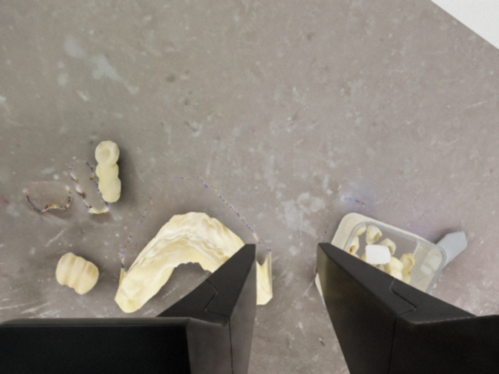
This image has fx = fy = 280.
the yellow dental model left-right relation to gripper: Left.
fingertips to point (214, 232): Left 0.030 m, up 0.001 m, forward 0.018 m.
point (239, 161) up/down offset (gripper frame): Up 0.029 m.
forward reach from the gripper tips to the yellow dental model: 0.017 m.
distance, fingertips to point (7, 218): 0.137 m.
required lateral move for point (239, 161): Left.
